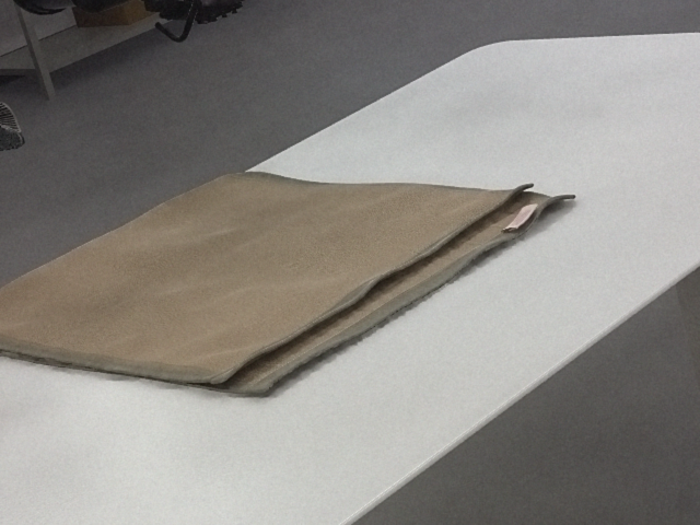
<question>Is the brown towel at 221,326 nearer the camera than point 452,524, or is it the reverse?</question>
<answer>The brown towel at 221,326.</answer>
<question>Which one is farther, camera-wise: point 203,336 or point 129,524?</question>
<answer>Point 203,336.</answer>
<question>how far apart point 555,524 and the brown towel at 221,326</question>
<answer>1.36 metres.</answer>
